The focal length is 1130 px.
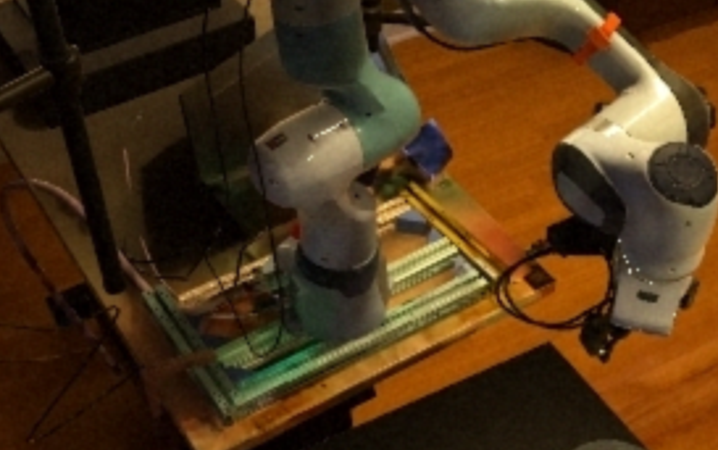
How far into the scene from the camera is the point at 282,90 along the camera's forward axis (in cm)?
189.7

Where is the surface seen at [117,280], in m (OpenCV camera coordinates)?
(-0.383, 0.088, 1.789)

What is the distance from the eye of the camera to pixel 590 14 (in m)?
1.180

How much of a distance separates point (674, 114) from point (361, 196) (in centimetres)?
52.5

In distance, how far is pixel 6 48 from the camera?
7.075 feet

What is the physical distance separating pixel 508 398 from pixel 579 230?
1.750 feet

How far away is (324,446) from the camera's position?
1.641m

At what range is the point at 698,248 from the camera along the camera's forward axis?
111.9 cm

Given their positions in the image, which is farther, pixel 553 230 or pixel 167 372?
pixel 167 372

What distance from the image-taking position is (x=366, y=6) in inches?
74.85

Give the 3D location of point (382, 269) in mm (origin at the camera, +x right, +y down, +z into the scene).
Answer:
(36, 67, 1687)

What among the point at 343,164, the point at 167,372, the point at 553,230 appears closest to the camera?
the point at 553,230

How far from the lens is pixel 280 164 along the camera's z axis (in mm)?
1413

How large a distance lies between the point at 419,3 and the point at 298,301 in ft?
1.991

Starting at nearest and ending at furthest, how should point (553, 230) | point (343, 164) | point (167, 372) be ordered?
point (553, 230)
point (343, 164)
point (167, 372)

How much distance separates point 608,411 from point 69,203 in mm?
956

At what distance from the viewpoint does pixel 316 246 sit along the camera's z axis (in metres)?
1.575

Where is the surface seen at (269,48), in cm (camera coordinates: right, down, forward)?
(-15.7, -30.9, 198.8)

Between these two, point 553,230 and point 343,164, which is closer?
point 553,230

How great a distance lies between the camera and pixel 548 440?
164.3 cm

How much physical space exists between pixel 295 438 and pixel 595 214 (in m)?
1.372

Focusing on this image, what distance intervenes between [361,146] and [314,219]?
131 millimetres
